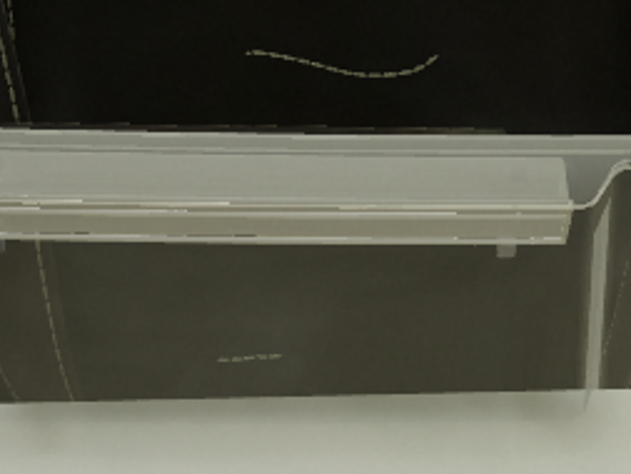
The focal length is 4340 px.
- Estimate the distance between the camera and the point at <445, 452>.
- 1.04 m.
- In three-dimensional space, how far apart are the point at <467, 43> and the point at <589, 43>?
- 0.04 m.
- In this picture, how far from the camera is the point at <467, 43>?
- 1.21 m.
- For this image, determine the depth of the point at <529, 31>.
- 1.21 m.
